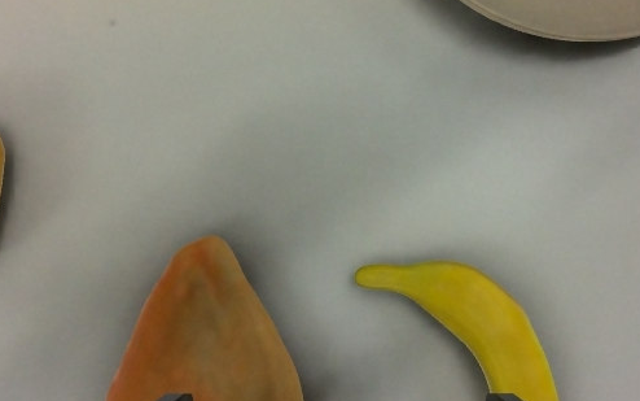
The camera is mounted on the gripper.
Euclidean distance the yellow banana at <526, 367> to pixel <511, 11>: 19.1 cm
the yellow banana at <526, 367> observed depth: 20.4 cm
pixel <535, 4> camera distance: 25.3 cm
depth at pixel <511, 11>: 25.1 cm
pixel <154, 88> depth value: 25.8 cm
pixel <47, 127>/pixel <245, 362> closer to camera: Pixel <245, 362>
